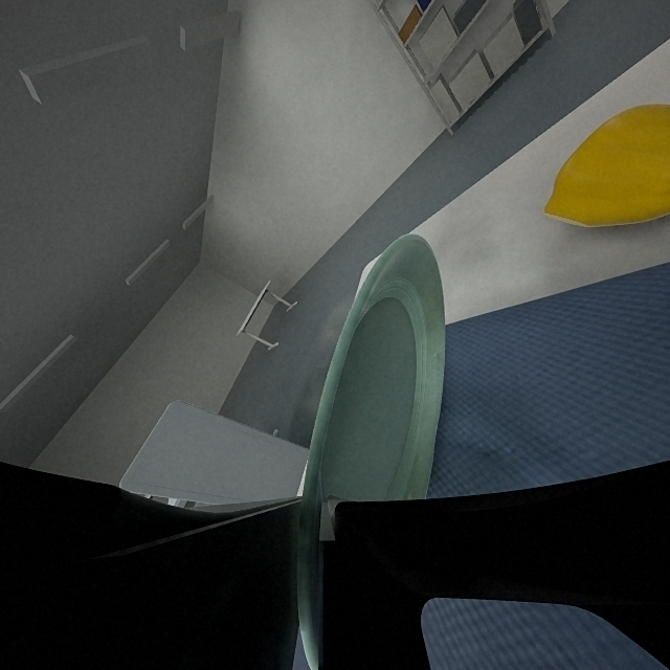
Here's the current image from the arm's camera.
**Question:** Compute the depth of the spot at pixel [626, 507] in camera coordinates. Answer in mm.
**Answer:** About 11 mm.

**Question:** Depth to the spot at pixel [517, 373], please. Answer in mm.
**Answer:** About 171 mm.

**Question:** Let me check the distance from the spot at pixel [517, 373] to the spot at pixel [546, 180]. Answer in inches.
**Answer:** About 12.6 in.

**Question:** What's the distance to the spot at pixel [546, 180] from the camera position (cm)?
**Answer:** About 29.6 cm.

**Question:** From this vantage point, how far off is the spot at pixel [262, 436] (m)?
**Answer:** About 1.258 m.

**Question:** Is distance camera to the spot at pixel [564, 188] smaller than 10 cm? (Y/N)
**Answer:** N.

